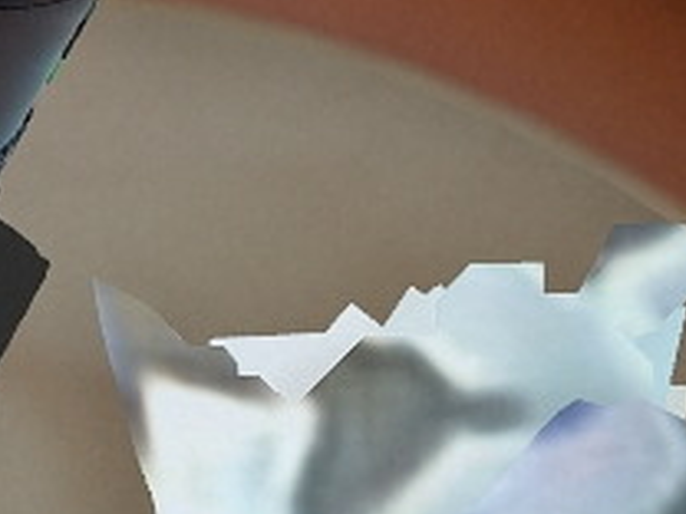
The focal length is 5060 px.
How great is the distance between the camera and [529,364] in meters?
0.557

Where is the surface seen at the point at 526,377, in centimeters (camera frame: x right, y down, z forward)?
(2.0, 1.3, 55.7)

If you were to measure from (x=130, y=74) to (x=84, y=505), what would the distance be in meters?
0.055

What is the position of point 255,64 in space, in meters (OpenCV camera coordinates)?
(-0.010, -0.023, 0.594)

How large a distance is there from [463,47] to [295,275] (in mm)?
33

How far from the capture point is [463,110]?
597mm

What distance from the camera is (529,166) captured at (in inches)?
23.46

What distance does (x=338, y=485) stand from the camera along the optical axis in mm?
557

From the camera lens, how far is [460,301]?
561 mm

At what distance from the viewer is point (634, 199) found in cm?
59.7

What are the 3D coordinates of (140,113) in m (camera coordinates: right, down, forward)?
(-0.024, -0.017, 0.588)

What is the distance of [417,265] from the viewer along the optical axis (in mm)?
587

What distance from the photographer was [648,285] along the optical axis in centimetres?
56.0

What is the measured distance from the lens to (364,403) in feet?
1.832
